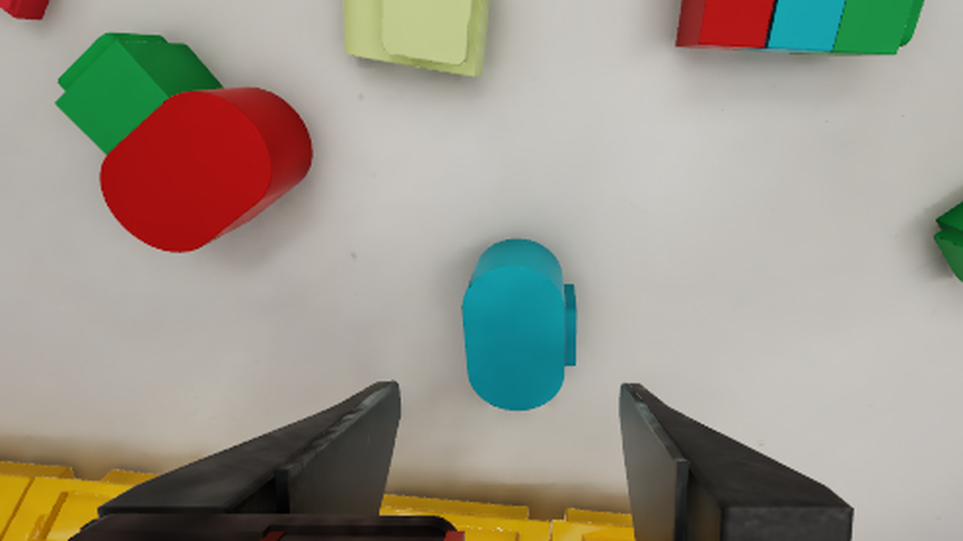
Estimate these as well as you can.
(1) You're looking through the wrist camera. How would you move to aim straight at the red oval toy brick at (201,178) in m?
Solution: 0.103 metres left, then 0.080 metres up
(2) offset fingertips→the blue oval toy brick at (526,355), gripper frame, all three axes
I need it in m.
Solution: 0.004 metres right, then 0.016 metres up, then 0.034 metres forward
(3) If the gripper were to line up with point (76,146), would it shift left or right?
Solution: Left
(4) Advance the TCP 0.019 metres along its approach direction: would it remain short of point (76,146)? Reply YES or NO.
Solution: YES
